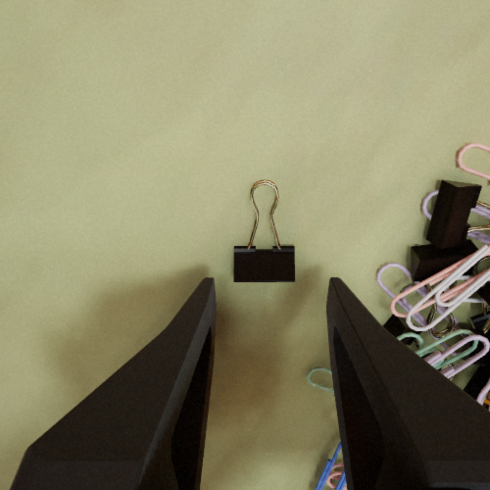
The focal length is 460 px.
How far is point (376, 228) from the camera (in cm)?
15.1
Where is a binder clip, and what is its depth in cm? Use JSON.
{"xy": [261, 265], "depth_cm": 15.0}
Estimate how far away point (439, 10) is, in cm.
12.7
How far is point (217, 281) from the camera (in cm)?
15.8
